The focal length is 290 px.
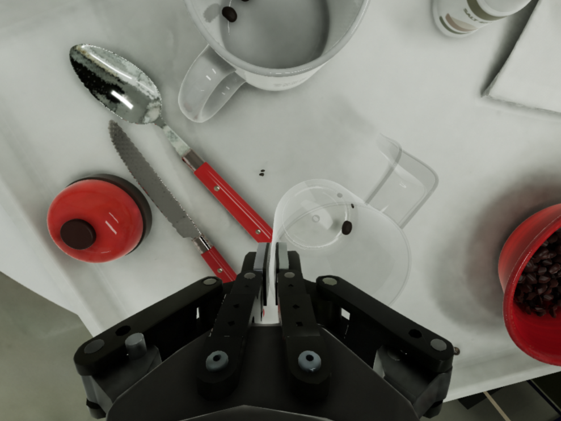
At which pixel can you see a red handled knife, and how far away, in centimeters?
(154, 185), 23.6 centimeters

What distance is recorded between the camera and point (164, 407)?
7.7 centimetres

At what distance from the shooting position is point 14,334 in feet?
3.783

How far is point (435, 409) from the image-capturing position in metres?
0.097

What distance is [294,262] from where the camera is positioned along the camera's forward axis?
0.161 m

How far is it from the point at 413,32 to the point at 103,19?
0.219 metres

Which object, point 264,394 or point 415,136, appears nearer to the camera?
point 264,394

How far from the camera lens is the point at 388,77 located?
0.219 meters

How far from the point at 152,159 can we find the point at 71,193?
60 millimetres

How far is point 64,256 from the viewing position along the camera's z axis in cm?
24.0

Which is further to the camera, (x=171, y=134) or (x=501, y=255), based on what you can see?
(x=501, y=255)

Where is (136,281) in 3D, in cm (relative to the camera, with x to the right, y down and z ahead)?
(-13.3, 6.5, 26.9)

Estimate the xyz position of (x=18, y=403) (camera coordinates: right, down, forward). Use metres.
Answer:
(-1.142, 0.841, 1.269)

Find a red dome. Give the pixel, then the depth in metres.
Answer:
(83, 222), 0.204 metres

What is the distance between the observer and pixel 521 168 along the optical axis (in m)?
0.245

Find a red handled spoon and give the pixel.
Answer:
[137,94]

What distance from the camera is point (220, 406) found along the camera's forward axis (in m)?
0.077

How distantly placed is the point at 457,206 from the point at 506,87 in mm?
97

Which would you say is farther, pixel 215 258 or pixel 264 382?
pixel 215 258

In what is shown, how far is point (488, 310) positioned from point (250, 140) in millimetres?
287
